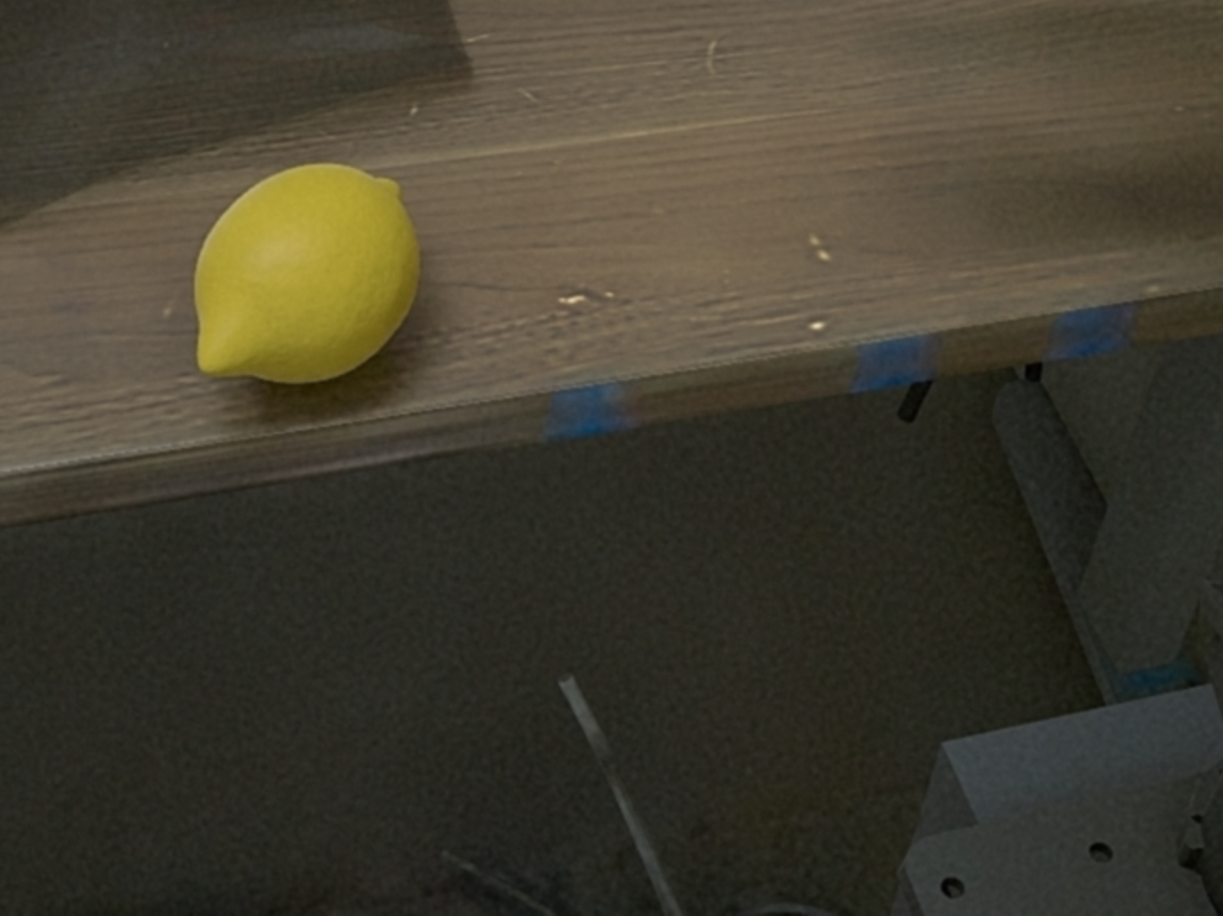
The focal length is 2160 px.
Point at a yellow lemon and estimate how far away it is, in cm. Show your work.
Position in the image: (316, 270)
Edges: (195, 274), (419, 274)
Span in pixels = 419 − 195 = 224 px
Physical span ≈ 6.5 cm
Distance = focal length × physical span / span in pixels = 2160 × 6.5 / 224 = 62.7 cm
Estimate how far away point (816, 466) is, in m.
1.810
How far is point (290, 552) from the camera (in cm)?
170.8
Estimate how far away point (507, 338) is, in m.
0.668
